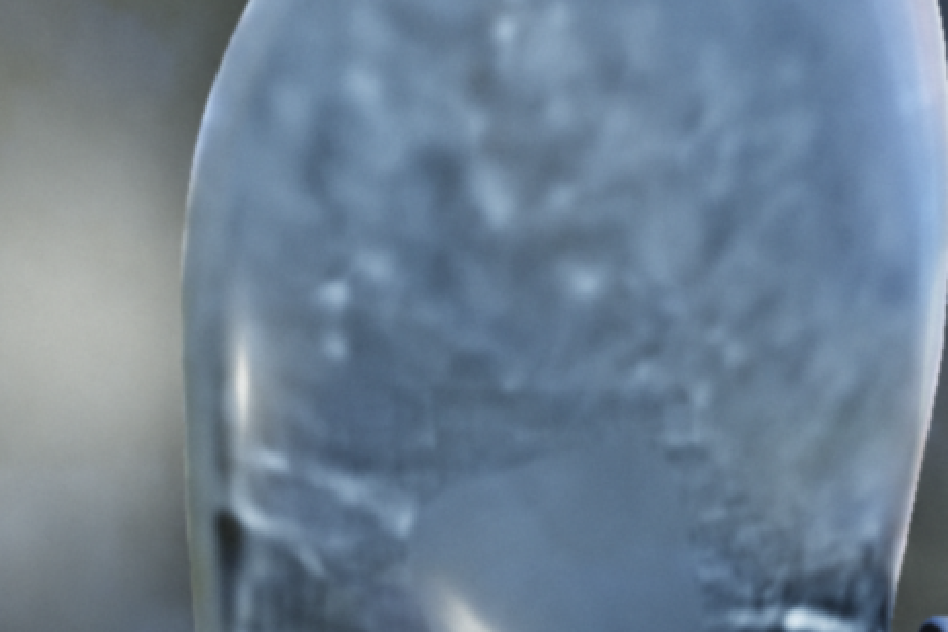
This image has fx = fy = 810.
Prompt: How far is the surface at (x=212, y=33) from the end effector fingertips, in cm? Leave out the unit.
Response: 7.9

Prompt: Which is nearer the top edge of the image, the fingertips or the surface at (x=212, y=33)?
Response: the surface at (x=212, y=33)

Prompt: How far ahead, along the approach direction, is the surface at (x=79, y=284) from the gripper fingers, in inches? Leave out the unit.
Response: 1.6

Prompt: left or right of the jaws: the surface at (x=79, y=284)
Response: left

